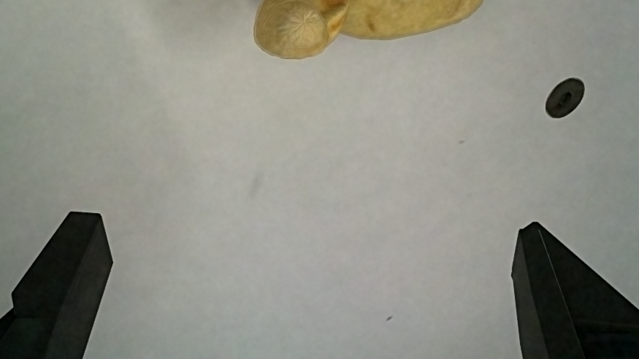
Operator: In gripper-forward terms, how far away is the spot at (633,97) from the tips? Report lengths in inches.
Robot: 7.9
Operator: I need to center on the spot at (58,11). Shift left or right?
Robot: left
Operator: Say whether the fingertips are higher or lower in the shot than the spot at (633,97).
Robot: lower
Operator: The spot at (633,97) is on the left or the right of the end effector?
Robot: right
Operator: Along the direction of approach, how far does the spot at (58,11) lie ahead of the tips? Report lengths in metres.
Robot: 0.105
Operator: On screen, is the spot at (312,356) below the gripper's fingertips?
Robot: yes
